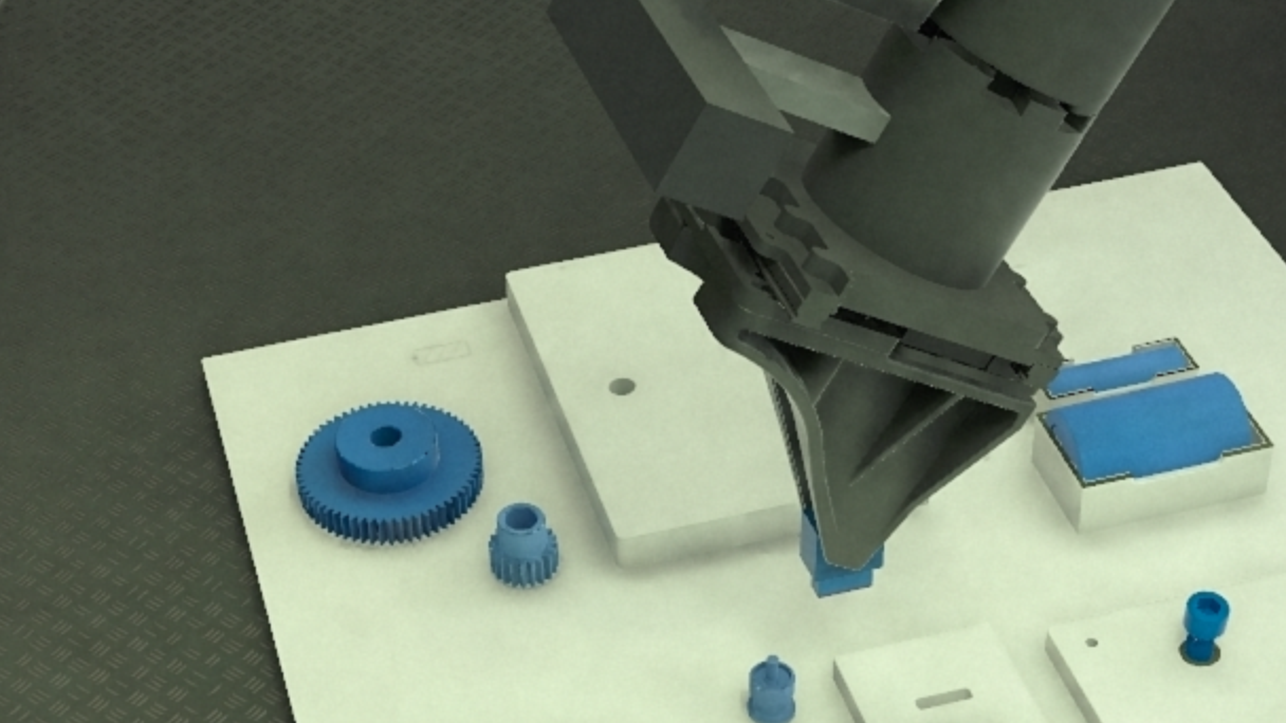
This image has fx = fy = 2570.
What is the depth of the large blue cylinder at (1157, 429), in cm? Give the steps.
True span ≈ 5.9 cm
Opposite edges: (1065, 450), (1245, 410)
Span in pixels = √((1245 − 1065)² + (450 − 410)²) = 184 px
Distance from the camera = focal length × true span ÷ span in pixels = 2570 × 5.9 ÷ 184 = 82.4 cm
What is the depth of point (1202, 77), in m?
1.035
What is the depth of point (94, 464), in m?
0.888
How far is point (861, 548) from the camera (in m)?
0.735
